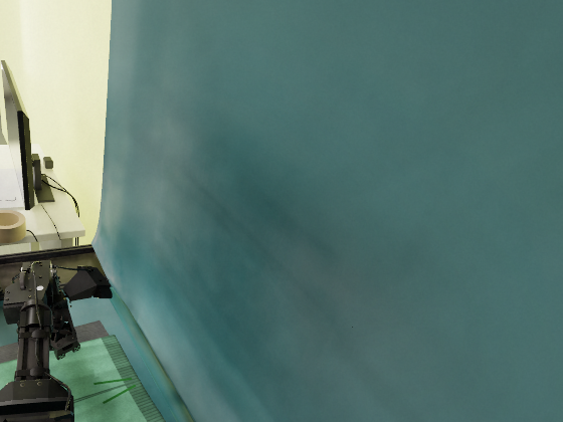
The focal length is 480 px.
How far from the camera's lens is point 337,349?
2.063 ft

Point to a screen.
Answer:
(21, 149)

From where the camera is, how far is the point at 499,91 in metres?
0.458

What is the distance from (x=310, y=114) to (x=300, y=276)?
215 mm

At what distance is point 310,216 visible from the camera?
650mm

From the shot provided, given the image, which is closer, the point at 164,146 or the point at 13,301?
the point at 13,301

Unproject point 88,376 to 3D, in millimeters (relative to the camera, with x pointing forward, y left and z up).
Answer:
(846, 373, -320)

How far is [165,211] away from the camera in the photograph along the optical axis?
100.2cm

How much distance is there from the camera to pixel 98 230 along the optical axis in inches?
53.24

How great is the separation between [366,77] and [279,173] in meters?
0.181

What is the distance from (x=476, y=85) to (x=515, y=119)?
1.88 inches

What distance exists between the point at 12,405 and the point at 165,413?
49.2 centimetres

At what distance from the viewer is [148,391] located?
977mm

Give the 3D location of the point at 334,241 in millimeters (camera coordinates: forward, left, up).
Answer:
(619, -61, -41)

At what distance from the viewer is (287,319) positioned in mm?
706

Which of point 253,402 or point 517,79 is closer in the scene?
point 517,79

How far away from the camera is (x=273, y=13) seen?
2.217 feet

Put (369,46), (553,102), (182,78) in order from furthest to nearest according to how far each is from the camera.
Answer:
(182,78)
(369,46)
(553,102)
